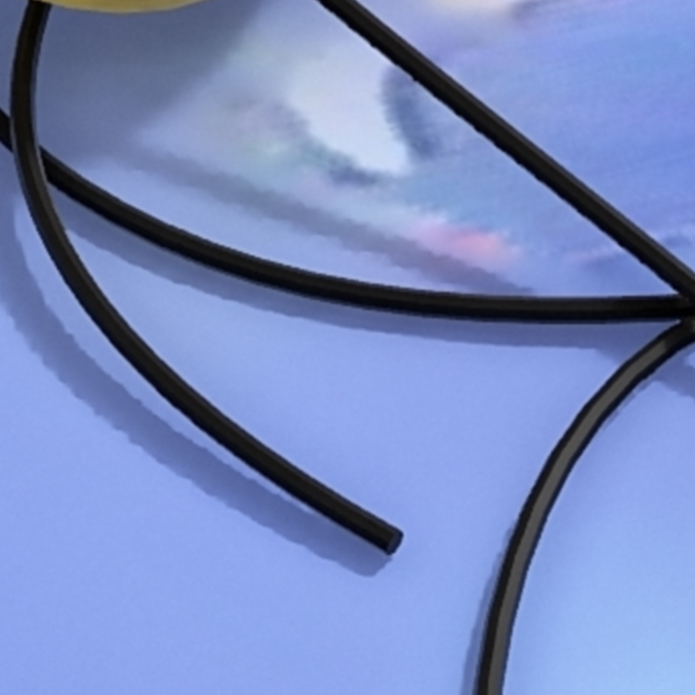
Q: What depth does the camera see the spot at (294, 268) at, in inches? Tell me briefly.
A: The depth at the spot at (294, 268) is 29 in.
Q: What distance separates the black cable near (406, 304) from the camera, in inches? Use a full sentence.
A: The image puts the black cable near (406, 304) at a depth of 29 in.
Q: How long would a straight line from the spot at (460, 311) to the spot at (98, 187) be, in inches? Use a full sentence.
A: The spot at (460, 311) and the spot at (98, 187) are 3 in apart.
